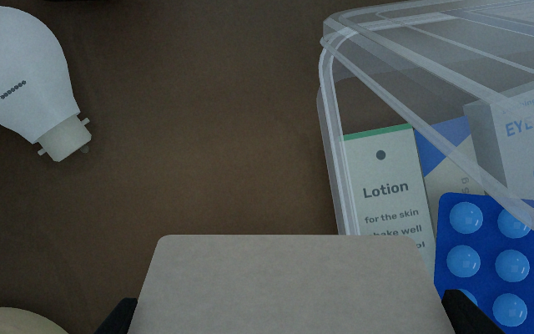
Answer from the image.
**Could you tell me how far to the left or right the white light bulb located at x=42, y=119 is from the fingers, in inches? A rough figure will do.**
Left 4in

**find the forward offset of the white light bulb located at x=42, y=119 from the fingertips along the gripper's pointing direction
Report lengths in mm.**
Around 94mm

